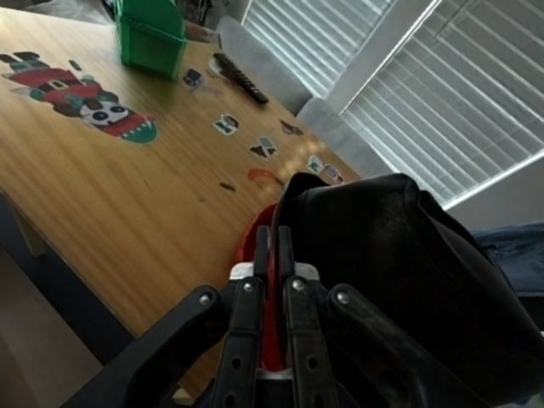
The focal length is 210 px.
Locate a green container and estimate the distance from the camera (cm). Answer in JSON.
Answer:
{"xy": [164, 44], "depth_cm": 31.3}

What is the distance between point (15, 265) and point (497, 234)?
1.475 metres

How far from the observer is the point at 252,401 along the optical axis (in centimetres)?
6.0

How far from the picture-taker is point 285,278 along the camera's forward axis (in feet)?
0.334

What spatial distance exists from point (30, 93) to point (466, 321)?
401mm

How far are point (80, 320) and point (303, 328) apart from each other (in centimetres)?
67.6

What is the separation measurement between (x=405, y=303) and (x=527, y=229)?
441mm

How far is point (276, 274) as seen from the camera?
0.143 meters

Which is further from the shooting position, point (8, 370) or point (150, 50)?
point (8, 370)

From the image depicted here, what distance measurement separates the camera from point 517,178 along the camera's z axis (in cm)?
102.8

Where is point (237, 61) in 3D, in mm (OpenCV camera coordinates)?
(-238, -986, 1474)

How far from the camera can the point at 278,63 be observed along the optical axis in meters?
1.378

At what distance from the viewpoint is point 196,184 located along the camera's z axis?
25.4 cm

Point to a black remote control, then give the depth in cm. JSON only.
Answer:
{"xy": [220, 58], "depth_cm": 46.9}

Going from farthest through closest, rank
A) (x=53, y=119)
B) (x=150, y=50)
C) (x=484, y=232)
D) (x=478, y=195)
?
1. (x=478, y=195)
2. (x=484, y=232)
3. (x=150, y=50)
4. (x=53, y=119)

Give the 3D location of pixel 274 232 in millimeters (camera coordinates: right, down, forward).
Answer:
(2, 21, 154)

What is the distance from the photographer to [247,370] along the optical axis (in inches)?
2.54

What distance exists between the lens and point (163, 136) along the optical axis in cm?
27.2

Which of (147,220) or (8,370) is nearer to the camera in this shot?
(147,220)
